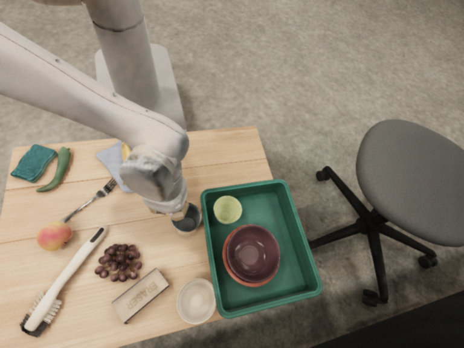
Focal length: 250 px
1. Estimate how far from the lens the silver fork is. Use metres. Just the number.
0.743
2. Would you mind estimating how wide the light green cup at column 226, row 207 is, in metres? Just the number.
0.084
3. Planning a pinch grasp: is the dark purple bowl at column 252, row 249 narrower than the 0.067 metres finger gap? (Y/N)
N
